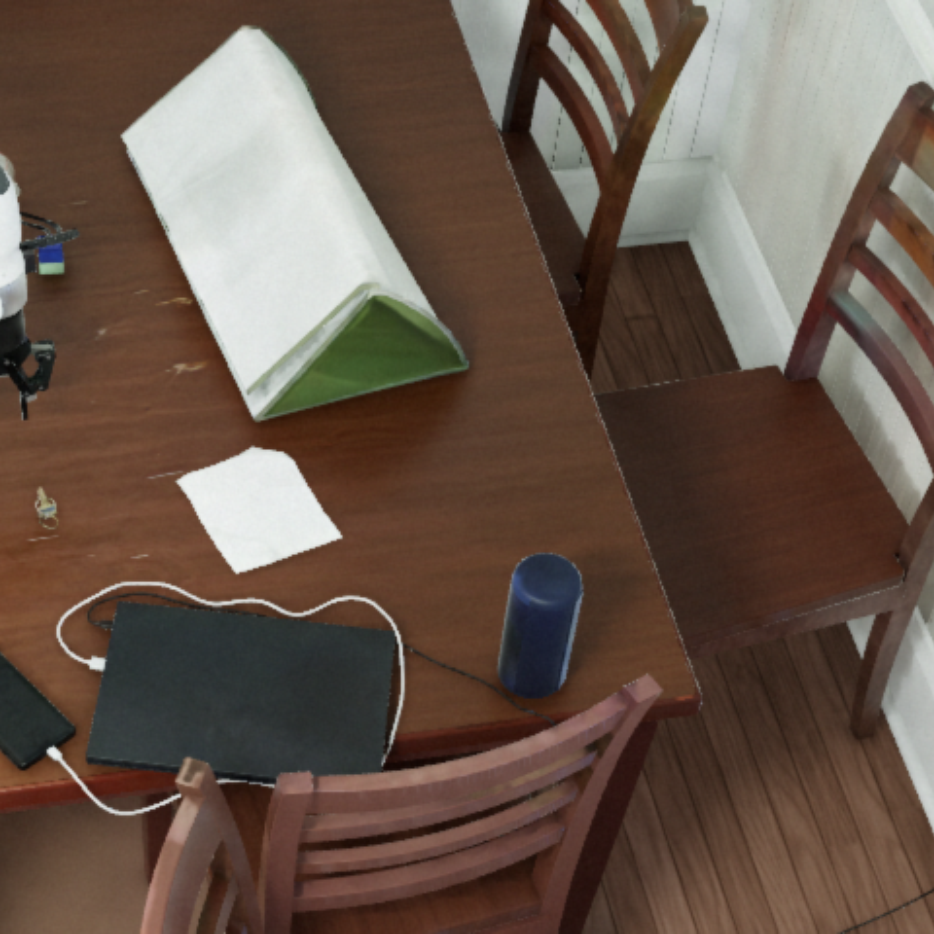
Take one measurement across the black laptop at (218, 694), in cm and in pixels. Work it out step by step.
Actual size ≈ 32.5 cm
Opposite edges: (101, 682), (386, 713)
Size in the image = √((386 - 101)² + (713 - 682)²) = 287 px
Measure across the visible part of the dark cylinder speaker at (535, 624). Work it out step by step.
Actual size ≈ 8.0 cm
Opposite edges: (503, 618), (573, 632)
Size in the image = √((573 - 503)² + (632 - 618)²) = 71 px
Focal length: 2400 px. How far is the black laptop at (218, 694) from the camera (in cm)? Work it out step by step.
Depth = focal length × actual size / size in the image = 2400 × 32.5 / 287 = 271.8 cm
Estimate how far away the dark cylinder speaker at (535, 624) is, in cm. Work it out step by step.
Depth = focal length × actual size / size in the image = 2400 × 8.0 / 71 = 270.4 cm
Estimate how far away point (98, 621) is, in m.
2.795
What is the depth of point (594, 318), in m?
3.713
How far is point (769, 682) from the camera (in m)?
3.728
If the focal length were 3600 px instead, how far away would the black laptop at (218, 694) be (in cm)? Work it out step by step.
Depth = focal length × actual size / size in the image = 3600 × 32.5 / 287 = 407.7 cm
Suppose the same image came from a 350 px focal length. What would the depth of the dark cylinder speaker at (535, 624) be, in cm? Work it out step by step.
Depth = focal length × actual size / size in the image = 350 × 8.0 / 71 = 39.4 cm
